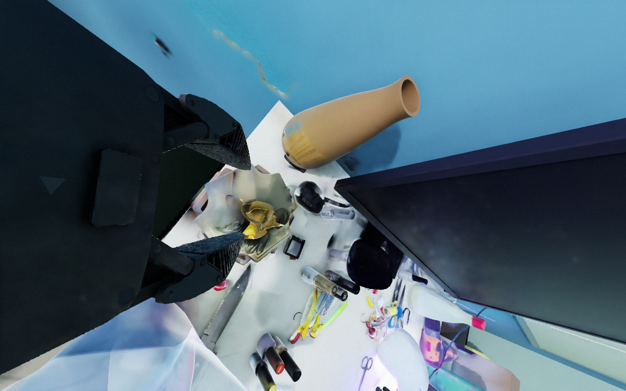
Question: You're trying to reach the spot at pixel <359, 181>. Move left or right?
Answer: right

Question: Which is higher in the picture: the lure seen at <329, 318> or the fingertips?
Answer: the fingertips

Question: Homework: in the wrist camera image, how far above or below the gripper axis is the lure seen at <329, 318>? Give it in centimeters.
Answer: 25.0 cm down

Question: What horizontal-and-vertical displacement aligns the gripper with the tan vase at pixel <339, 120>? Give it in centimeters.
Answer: 9.8 cm right, 11.0 cm up

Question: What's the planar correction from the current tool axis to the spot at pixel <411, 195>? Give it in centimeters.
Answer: 19.6 cm right, 1.1 cm up

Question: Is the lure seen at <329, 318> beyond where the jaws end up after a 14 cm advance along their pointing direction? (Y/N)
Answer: Y

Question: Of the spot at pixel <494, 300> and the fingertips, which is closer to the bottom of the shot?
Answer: the spot at pixel <494, 300>

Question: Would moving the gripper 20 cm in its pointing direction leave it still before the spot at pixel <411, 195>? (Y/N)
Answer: N

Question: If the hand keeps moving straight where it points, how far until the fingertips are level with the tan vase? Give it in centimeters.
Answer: 6.2 cm

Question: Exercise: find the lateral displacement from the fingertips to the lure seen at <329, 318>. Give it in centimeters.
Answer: 7.7 cm right

